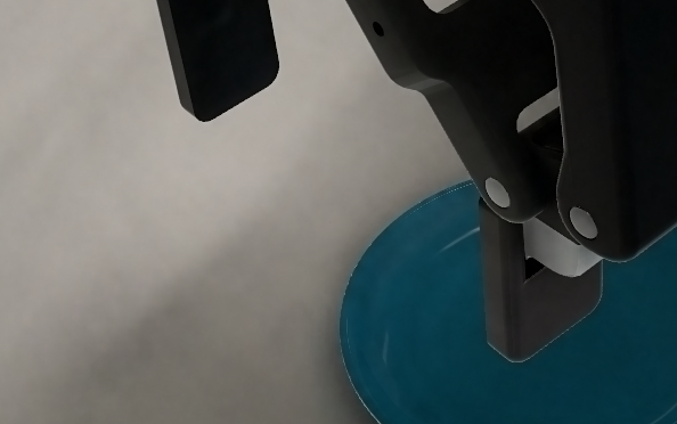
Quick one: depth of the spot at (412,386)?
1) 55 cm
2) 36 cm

2

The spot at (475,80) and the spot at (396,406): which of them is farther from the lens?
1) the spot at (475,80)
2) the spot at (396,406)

2

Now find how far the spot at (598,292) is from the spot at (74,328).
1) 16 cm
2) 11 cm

1

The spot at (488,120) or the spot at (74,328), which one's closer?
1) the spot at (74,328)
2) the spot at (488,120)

2

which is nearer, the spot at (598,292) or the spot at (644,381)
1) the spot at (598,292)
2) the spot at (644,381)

1

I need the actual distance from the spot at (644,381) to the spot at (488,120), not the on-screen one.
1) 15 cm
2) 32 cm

1

